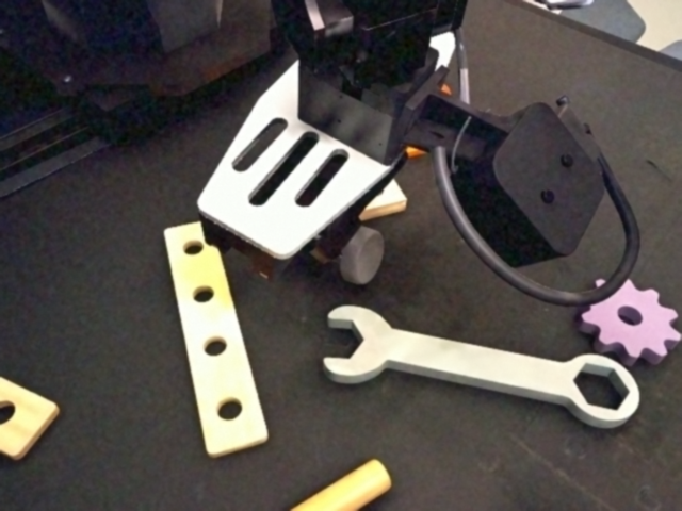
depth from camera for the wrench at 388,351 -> ~30.9 cm
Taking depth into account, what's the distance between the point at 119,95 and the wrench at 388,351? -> ~25.7 cm
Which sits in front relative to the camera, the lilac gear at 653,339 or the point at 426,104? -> the point at 426,104
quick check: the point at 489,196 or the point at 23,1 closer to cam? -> the point at 489,196
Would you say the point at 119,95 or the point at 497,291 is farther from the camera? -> the point at 119,95
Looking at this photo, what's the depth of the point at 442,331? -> ~33.0 cm
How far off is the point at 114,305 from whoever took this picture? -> ~33.6 cm
